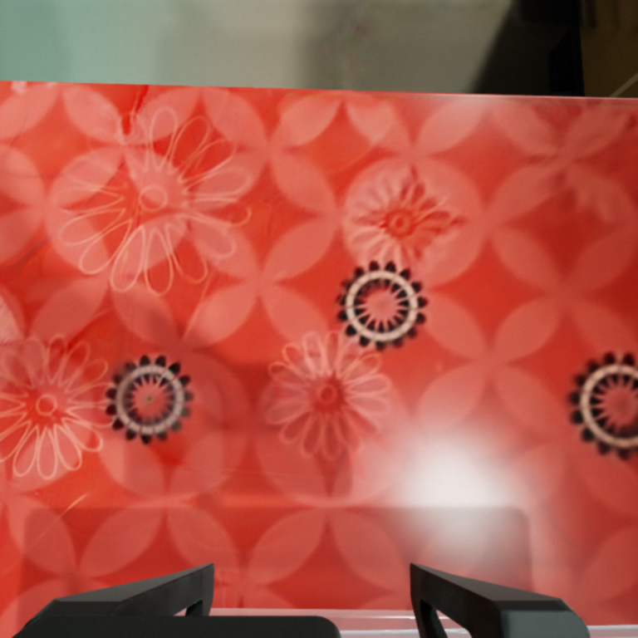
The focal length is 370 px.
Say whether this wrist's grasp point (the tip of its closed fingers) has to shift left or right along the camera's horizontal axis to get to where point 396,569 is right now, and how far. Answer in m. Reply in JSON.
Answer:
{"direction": "right", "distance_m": 0.047}

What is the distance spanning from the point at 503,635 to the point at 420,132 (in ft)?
0.826

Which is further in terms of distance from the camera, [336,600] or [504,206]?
[504,206]

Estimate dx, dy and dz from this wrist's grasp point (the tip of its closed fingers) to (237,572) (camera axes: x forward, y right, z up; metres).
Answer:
(0.059, -0.044, -0.038)

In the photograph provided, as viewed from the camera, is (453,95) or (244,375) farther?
(453,95)

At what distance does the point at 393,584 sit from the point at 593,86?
44.81 inches

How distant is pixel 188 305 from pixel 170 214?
0.061 meters

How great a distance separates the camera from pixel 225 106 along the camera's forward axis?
9.67 inches

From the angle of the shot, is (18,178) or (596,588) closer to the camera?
(596,588)

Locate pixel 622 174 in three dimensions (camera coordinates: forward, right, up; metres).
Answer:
(0.238, 0.195, 0.093)

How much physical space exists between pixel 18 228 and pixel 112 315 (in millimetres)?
86

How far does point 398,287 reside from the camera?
0.230 meters

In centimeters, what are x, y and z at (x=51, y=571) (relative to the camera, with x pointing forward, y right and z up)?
(21.3, -15.4, -14.6)

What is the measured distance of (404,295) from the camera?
230 millimetres

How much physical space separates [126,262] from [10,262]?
74 millimetres

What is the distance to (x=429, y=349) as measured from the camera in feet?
0.741

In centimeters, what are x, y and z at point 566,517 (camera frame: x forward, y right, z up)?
(21.4, 14.3, -11.5)

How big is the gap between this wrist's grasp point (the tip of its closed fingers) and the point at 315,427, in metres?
0.081

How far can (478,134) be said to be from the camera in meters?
0.242

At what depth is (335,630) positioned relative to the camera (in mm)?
80

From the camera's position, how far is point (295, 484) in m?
0.217

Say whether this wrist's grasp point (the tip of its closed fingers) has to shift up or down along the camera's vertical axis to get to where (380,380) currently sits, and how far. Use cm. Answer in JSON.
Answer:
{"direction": "up", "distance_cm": 7.1}

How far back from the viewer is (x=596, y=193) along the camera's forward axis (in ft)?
0.776

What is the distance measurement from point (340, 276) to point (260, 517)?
5.95 inches

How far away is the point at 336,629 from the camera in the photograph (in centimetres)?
8.1
